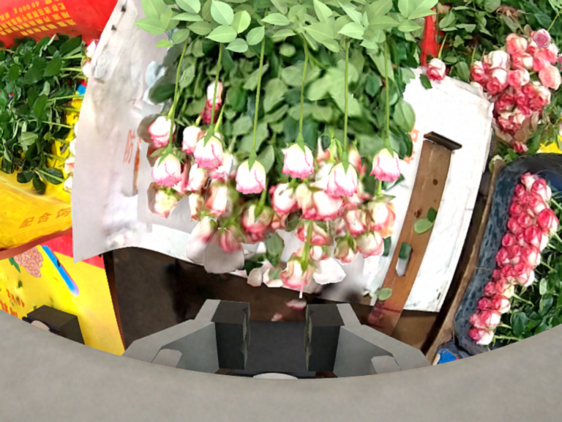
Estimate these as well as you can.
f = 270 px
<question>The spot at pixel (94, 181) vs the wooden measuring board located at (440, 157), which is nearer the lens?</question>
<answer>The spot at pixel (94, 181).</answer>
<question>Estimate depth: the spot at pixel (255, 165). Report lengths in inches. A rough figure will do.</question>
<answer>Around 13 in.</answer>
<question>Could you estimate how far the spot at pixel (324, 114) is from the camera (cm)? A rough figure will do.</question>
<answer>Around 35 cm.</answer>
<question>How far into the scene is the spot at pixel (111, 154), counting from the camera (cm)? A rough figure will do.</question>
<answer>Around 44 cm.</answer>
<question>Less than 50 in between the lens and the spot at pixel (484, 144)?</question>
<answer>Yes.</answer>
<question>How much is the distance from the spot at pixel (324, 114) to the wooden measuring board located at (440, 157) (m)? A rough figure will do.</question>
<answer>Around 0.35 m.</answer>
